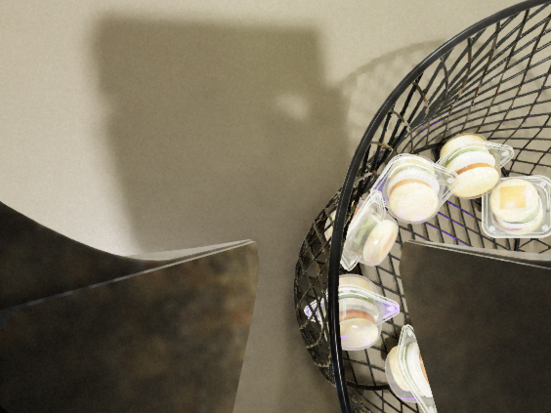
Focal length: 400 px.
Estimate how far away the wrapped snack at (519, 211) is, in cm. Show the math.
Real size ≈ 3.3 cm
Edge pixels: (519, 176), (519, 237)
Apparent size = 237 - 176 = 61 px
Depth = focal length × real size / apparent size = 400 × 3.3 / 61 = 21.6 cm
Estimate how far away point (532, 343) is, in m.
0.051
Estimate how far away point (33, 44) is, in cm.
17.1
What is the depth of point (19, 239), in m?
0.027
